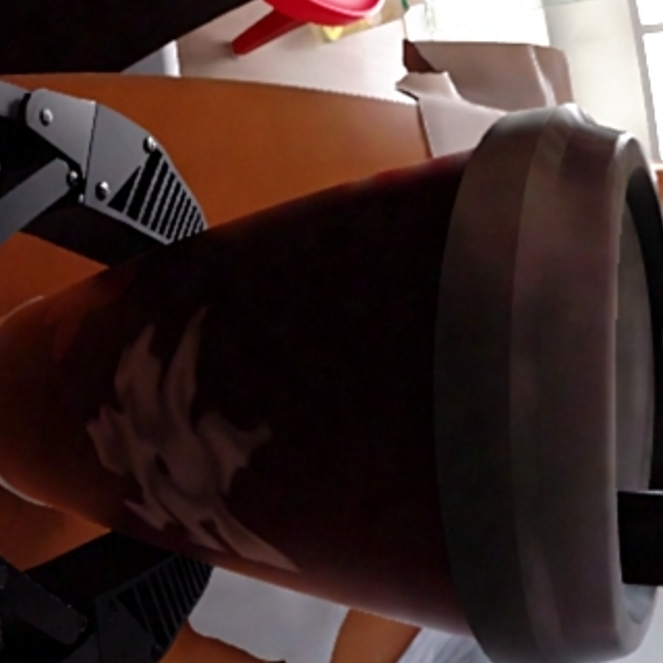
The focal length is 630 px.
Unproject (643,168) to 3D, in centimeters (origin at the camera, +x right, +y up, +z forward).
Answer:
(4.6, 2.6, 8.6)

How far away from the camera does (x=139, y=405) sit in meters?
0.101

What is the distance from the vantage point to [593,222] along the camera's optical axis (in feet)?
0.201

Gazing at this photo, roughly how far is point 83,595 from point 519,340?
100 millimetres

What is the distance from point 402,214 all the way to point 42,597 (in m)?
0.087

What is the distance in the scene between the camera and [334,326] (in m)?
0.076

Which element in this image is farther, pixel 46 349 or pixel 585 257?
pixel 46 349

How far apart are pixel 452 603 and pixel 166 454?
0.166 ft

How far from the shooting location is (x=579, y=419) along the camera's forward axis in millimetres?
56

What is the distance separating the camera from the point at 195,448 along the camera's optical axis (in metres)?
0.092

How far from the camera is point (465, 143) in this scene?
18.12 inches

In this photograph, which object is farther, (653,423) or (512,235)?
(653,423)

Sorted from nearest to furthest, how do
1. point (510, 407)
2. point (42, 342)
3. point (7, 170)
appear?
point (510, 407), point (7, 170), point (42, 342)

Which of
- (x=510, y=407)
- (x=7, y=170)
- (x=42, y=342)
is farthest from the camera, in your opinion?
(x=42, y=342)

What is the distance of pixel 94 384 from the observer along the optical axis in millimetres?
112

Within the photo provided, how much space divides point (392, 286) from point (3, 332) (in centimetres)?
13.4

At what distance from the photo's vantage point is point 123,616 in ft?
0.390

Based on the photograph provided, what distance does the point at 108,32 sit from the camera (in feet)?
1.243

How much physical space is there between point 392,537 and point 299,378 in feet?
0.074

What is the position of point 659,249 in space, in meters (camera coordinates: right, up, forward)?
(0.061, 0.017, 0.108)

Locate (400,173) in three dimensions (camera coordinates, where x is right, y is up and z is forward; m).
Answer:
(0.010, 0.023, 0.090)
